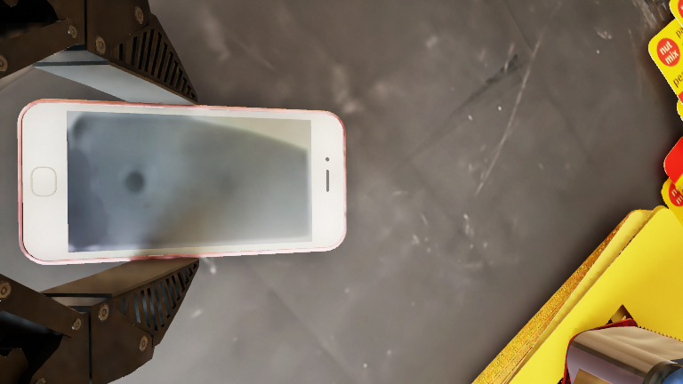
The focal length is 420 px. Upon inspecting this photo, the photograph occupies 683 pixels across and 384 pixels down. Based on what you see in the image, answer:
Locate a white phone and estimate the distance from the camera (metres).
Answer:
(164, 165), 0.187 metres

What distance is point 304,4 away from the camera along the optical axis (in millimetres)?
242

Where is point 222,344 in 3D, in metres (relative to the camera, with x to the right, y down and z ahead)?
(-0.065, 0.083, 0.232)

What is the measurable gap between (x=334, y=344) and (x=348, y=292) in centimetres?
3.1

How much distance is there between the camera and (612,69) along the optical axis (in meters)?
0.31

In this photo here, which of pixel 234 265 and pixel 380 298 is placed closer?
pixel 234 265

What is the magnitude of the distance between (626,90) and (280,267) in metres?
0.28

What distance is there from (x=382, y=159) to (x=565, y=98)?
145mm

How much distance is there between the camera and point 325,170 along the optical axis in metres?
0.21

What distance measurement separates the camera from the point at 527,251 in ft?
0.95

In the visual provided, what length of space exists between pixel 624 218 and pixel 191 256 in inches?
11.92

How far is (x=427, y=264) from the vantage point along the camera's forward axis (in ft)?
0.88

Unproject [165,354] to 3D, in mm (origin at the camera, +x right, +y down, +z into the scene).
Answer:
(-92, 85, 223)

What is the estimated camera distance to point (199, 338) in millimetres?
228

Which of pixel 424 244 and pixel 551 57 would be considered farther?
pixel 551 57

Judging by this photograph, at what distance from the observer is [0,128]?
7.90 inches

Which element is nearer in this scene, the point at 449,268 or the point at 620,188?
the point at 449,268

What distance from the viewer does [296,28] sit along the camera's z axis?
241mm
